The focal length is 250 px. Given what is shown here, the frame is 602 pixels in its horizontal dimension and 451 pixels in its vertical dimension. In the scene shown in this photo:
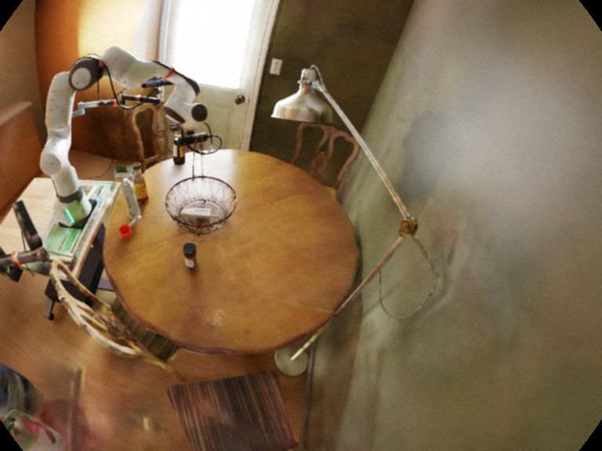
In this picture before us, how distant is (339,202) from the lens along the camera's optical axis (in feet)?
6.345

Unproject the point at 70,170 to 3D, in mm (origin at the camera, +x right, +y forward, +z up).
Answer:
(-896, 647, 215)

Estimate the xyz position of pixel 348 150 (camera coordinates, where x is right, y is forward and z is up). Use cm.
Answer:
(38.8, 193.1, 61.2)

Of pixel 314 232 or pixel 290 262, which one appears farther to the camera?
pixel 314 232

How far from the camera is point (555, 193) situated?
0.835 ft

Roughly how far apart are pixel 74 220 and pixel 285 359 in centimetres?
137.6

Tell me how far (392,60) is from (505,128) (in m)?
1.317

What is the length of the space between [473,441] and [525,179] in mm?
501

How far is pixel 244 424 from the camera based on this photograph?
0.719 metres

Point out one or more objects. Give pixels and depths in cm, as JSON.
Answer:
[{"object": "white spray bottle", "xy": [133, 207], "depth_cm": 87.4}, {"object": "floor lamp", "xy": [306, 111], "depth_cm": 69.9}, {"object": "chair", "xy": [331, 132], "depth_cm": 171.5}]

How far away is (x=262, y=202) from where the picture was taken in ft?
3.940

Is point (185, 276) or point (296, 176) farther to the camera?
point (296, 176)

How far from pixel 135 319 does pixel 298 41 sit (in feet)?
5.966

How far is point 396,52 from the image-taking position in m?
1.278

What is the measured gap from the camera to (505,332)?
0.976 feet

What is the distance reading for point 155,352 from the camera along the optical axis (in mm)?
827

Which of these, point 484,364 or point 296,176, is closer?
point 484,364

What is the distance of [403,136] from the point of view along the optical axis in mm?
984
